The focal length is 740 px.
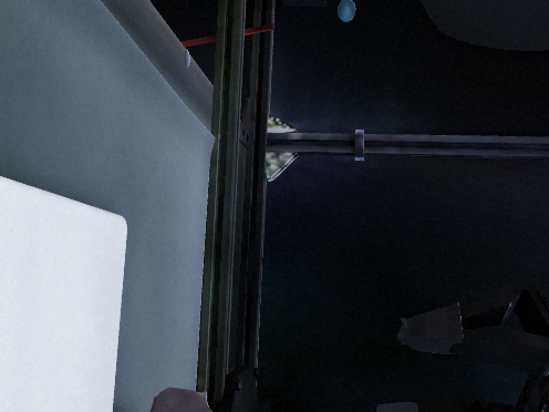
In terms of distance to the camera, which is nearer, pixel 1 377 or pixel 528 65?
pixel 1 377

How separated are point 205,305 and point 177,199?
12.1 cm

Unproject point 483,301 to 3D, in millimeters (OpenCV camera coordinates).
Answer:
(117, 53, 430)

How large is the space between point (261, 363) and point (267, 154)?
0.734 feet

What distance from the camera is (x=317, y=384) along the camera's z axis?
79.8cm

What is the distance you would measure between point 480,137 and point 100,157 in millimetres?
496

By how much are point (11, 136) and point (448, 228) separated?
575 mm

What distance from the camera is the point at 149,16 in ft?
1.337

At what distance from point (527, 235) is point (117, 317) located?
514 mm

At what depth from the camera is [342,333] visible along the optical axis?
0.780 m

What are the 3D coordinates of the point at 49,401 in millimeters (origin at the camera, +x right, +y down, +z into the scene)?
(-83, 71, 271)

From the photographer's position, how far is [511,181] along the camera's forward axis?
0.758m

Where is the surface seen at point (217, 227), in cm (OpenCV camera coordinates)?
(-4.5, 1.7, 58.4)

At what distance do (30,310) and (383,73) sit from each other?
2.038ft

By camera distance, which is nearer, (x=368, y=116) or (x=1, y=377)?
(x=1, y=377)

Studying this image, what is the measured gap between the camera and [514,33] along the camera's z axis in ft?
2.786

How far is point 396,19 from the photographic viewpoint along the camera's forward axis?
0.853 metres

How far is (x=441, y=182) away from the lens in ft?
2.513

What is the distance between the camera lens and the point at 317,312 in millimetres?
781

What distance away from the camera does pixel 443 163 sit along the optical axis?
30.25 inches
